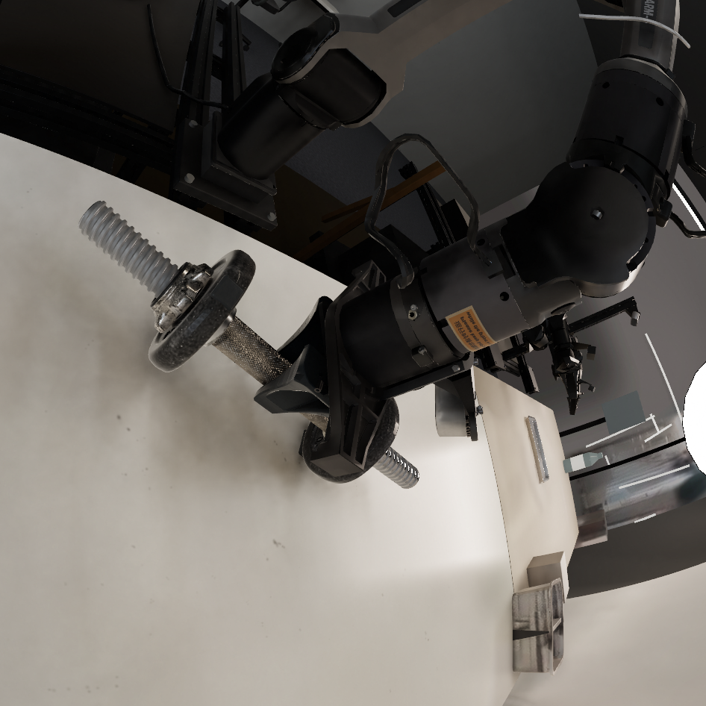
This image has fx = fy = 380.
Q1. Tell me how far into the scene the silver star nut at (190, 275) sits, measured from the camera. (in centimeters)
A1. 20.8

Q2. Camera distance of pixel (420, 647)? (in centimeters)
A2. 34.5

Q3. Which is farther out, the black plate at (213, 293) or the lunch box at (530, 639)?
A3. lunch box

